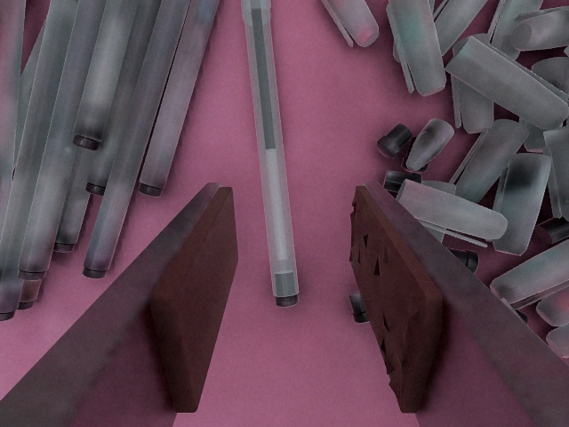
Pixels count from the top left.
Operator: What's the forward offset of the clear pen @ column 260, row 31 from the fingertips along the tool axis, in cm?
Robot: 5.6 centimetres
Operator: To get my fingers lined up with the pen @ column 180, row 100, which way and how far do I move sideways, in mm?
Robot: 42 millimetres left
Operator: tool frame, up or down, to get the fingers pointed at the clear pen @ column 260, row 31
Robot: Up
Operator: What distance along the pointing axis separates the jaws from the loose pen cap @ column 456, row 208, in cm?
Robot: 1.3 centimetres
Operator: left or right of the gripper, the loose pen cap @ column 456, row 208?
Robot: Right
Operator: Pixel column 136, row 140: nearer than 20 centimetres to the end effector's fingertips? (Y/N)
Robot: Y
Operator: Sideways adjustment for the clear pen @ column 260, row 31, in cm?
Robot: 1.1 centimetres left
